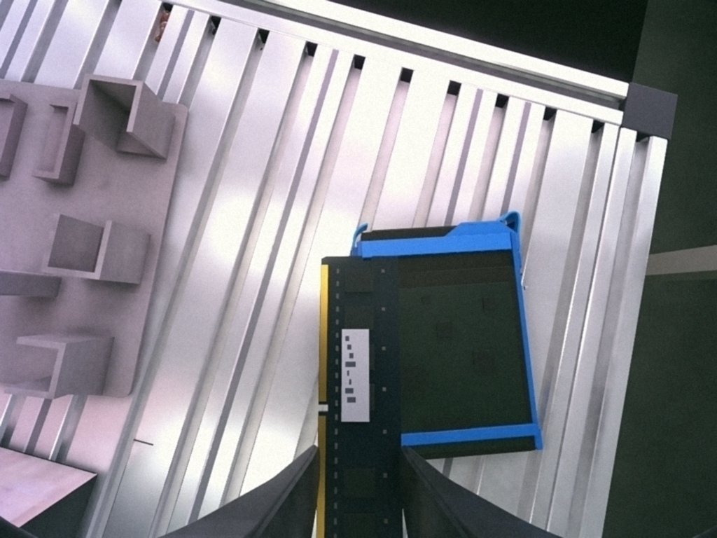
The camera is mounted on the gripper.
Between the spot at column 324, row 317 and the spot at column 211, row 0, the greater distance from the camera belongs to the spot at column 211, row 0.
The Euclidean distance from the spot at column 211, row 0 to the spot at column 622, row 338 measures 41.4 cm.
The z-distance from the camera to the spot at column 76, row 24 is 25.4 cm.
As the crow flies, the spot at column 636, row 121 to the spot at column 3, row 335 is 49.8 cm.
